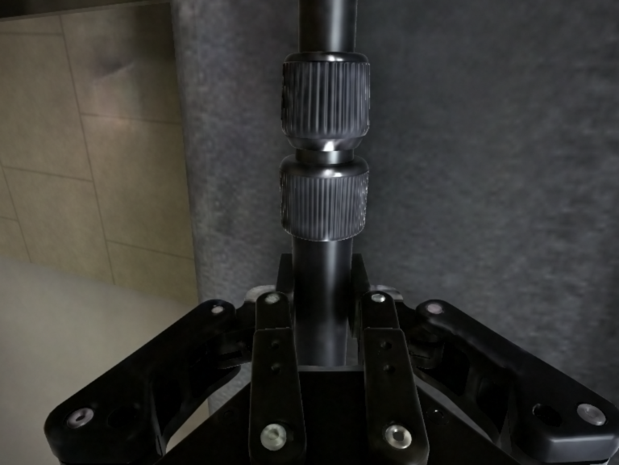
- Checking: how far is the spot at column 503, row 269 from the black rod at pixel column 317, row 79? In centimetres, please. Digits only.
= 12.3
- Tell me if the black rod at pixel column 317, row 79 is farther away than the spot at column 85, row 141. Write 1 for yes and 0 for no.
= 0
- Please compute the straight-line distance between the spot at column 538, row 384 and the spot at column 222, row 84. In centimetres, please. Digits only.
= 16.7
